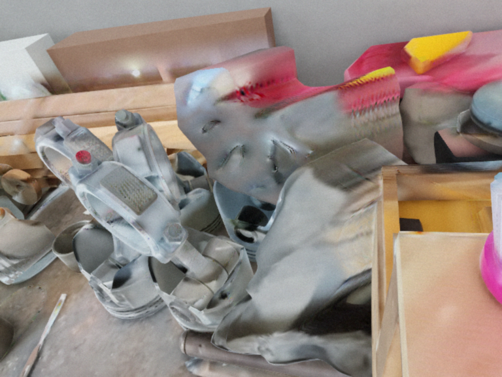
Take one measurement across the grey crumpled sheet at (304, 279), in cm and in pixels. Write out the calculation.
True size ≈ 17.3 cm
Edges: (290, 364), (326, 154)
Size in pixels = √((326 - 290)² + (364 - 154)²) = 213 px
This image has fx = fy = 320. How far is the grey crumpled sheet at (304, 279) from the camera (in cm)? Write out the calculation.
Depth = focal length × true size / size in pixels = 320 × 17.3 / 213 = 26.0 cm
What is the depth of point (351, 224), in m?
0.259
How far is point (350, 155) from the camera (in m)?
0.284
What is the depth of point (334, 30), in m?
0.552
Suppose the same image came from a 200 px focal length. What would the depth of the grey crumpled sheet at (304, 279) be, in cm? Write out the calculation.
Depth = focal length × true size / size in pixels = 200 × 17.3 / 213 = 16.2 cm
